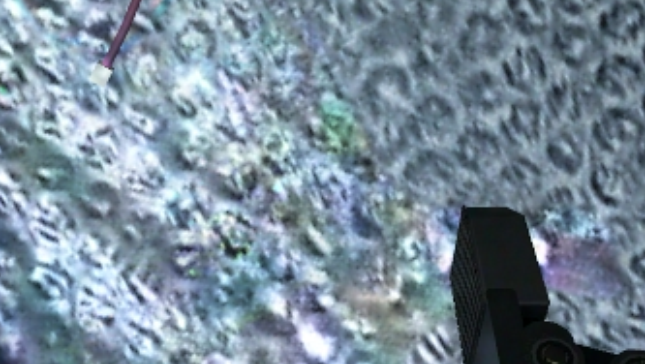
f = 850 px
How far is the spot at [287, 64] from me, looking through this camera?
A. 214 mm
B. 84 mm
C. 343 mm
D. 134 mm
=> A
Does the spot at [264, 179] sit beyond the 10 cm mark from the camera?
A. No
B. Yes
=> B
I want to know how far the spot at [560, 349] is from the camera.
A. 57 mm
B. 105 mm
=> B
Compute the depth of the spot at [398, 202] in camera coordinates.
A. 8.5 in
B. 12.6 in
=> A
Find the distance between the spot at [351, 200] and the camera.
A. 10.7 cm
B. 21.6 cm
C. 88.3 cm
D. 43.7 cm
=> B
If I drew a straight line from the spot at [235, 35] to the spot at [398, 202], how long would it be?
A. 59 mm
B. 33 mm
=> A
